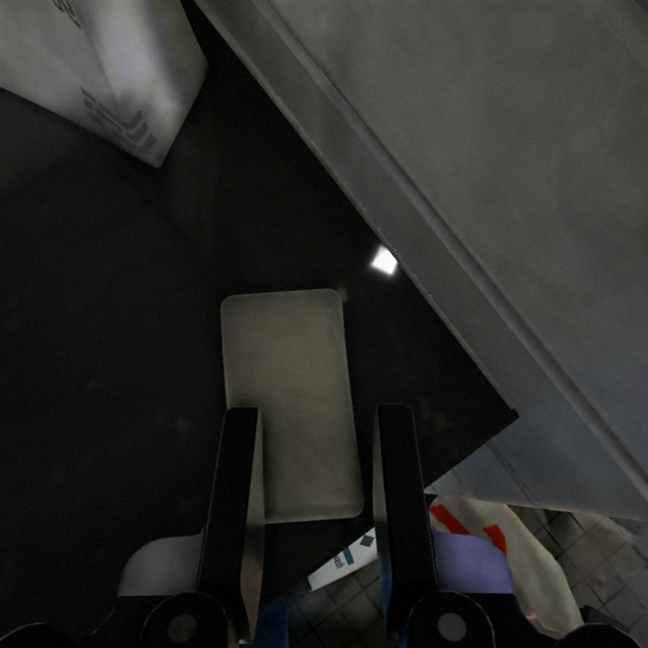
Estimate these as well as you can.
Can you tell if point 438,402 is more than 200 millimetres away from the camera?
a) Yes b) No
b

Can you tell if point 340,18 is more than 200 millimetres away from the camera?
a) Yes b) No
b

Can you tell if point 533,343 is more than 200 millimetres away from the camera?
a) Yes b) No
b

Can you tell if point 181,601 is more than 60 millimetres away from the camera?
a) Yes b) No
a

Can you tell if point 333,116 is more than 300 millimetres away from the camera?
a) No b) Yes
a

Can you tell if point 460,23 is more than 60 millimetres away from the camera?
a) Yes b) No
a

